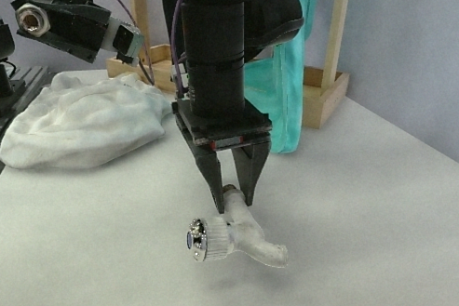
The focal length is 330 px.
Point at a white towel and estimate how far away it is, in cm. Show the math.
Pixel: (120, 118)
Endpoints: (12, 121), (160, 119)
Size in the image = sqrt((160 - 12)^2 + (121 - 119)^2) = 148 px
Physical size: about 25.3 cm
Distance from the camera = focal length * physical size / size in the image = 330 * 25.3 / 148 = 56.4 cm
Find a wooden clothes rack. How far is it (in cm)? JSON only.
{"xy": [325, 94], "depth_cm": 64.3}
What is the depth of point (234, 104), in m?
0.32
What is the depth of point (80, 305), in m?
0.30
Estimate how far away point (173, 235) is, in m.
0.38
